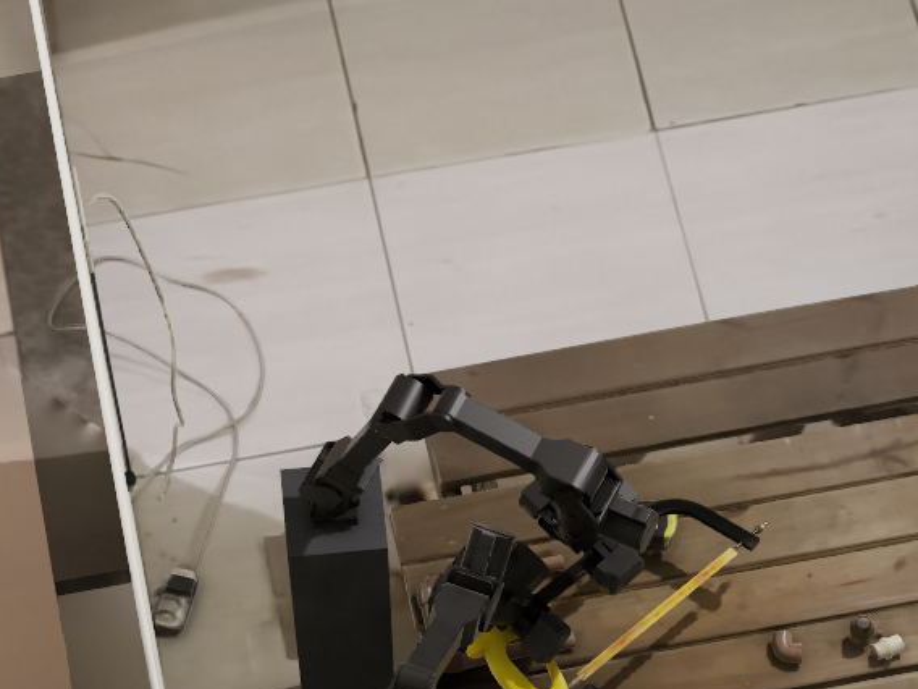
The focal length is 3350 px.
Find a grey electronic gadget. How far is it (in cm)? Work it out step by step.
Location: (178, 610)
Edge pixels: (167, 632), (186, 569)
Size in pixels = sqrt((186 - 167)^2 + (632 - 569)^2) = 66 px
Real size ≈ 11.2 cm
Distance from the camera = focal length * real size / size in pixels = 3350 * 11.2 / 66 = 568.5 cm
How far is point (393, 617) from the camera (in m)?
5.378
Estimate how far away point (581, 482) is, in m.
4.229
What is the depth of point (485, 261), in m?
5.697
